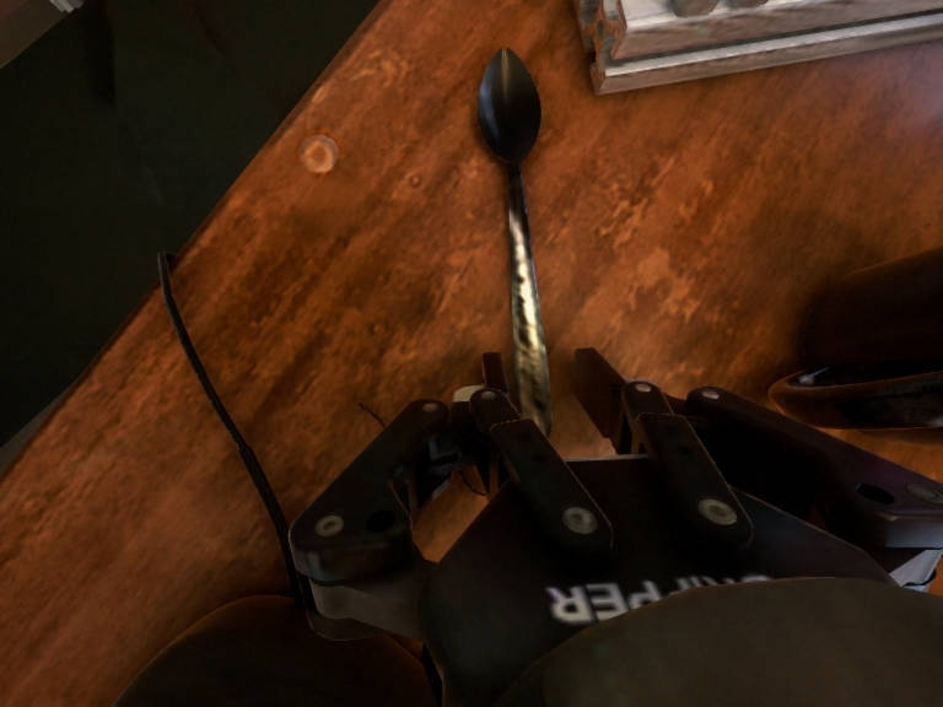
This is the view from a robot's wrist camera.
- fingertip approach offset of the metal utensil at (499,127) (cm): 6.4
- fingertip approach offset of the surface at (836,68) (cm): 8.0
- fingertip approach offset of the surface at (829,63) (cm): 8.1
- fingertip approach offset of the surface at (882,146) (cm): 5.9
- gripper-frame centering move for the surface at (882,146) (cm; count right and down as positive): [18.2, -9.3]
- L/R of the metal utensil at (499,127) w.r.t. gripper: left
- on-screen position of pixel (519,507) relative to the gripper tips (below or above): below
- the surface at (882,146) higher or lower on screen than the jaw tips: higher
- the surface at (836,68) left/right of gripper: right
